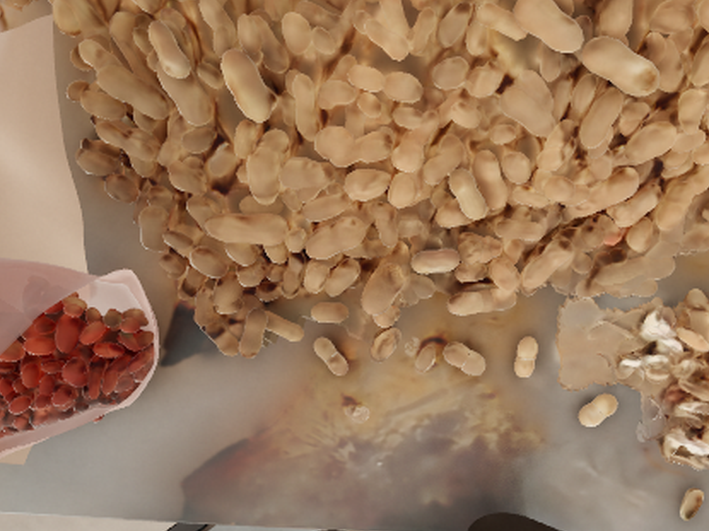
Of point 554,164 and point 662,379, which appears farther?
point 662,379

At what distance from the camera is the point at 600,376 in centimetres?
25.3

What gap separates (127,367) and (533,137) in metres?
0.262

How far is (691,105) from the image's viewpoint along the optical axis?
7.88 inches

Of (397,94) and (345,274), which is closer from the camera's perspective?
(397,94)

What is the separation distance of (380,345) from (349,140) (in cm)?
11.8

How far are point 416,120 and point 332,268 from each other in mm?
94

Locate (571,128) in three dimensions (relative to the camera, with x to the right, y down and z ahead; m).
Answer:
(0.112, -0.069, 0.215)

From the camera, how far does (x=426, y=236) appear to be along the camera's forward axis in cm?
25.9

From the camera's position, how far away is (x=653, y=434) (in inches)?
9.86

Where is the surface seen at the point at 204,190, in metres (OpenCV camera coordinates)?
(-0.077, -0.039, 0.245)

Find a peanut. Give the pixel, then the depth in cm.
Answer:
[241, 65], 21.7 cm

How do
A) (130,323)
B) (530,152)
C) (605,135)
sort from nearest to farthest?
(605,135) < (530,152) < (130,323)

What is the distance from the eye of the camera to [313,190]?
229 mm

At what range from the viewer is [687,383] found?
0.792 feet

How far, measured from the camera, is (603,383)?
25.3cm

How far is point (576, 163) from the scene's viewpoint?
0.233 meters

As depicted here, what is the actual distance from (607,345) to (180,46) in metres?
0.289
